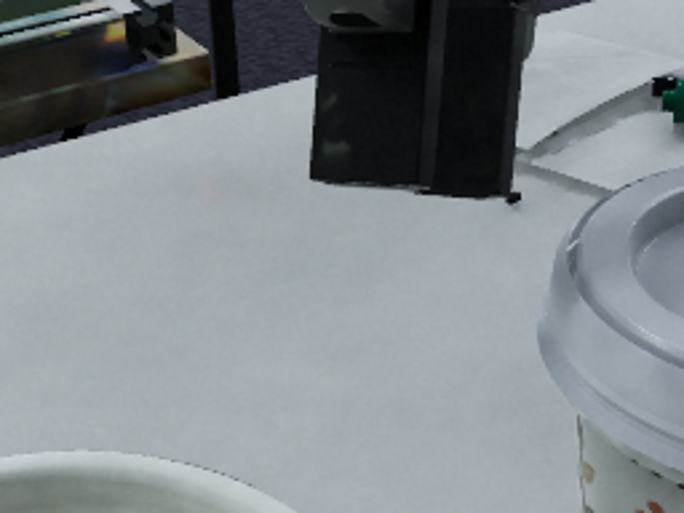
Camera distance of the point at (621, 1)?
75.4 cm
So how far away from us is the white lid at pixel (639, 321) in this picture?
24.5 cm
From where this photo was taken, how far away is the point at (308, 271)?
52.3 cm
